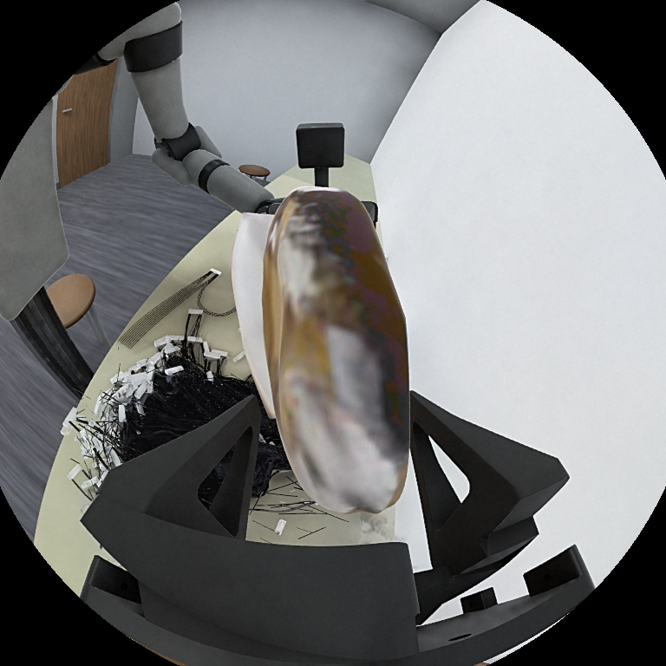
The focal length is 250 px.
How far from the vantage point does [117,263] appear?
1.268 m

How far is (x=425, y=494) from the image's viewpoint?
3.20 inches

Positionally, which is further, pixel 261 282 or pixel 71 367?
pixel 71 367

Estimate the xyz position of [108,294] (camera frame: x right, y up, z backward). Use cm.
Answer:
(-138.9, 23.9, -111.8)

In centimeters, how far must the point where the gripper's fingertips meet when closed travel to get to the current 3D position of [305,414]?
4.3

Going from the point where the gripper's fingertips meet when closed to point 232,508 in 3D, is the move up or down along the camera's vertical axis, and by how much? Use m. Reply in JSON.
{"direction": "down", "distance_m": 0.035}

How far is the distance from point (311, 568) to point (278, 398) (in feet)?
0.202

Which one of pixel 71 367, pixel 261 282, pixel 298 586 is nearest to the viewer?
pixel 298 586

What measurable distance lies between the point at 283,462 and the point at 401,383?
0.843 feet

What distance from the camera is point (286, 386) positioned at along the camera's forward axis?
0.248 ft

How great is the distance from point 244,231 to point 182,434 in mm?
232

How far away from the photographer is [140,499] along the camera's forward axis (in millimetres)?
34

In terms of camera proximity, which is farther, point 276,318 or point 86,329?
point 86,329

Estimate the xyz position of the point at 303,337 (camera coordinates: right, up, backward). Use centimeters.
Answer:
(-0.9, -0.1, -7.8)

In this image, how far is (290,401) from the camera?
74 mm

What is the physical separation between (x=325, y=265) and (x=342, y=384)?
1.56 inches

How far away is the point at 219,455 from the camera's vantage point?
69mm

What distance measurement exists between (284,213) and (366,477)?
108 mm

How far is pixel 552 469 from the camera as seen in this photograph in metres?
0.036

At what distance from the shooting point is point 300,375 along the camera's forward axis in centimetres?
7.5

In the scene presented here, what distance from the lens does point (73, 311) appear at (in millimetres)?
565

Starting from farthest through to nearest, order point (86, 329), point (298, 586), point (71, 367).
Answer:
1. point (86, 329)
2. point (71, 367)
3. point (298, 586)

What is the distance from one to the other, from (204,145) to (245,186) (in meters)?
0.166

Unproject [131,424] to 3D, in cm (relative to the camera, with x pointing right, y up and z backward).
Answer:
(-24.0, -10.9, -21.9)

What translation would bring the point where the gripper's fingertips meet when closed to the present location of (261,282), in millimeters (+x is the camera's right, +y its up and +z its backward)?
(-41, 63, -28)

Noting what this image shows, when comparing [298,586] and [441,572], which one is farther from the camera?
[441,572]

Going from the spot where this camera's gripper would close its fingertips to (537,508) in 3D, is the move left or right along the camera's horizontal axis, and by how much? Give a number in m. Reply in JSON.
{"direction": "right", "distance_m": 0.055}
